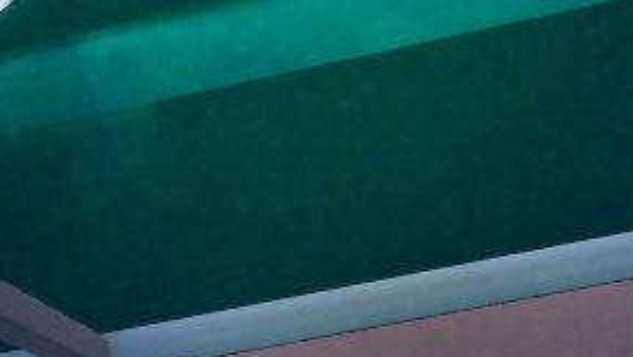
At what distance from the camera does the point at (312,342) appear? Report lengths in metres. 1.61 m
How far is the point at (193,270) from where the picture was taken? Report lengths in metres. 1.65 m
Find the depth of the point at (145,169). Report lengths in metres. 1.69 m
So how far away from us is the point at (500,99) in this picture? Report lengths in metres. 1.63 m
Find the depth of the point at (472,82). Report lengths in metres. 1.64 m
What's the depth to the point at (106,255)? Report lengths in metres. 1.67 m
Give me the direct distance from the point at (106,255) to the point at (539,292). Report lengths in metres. 0.44 m
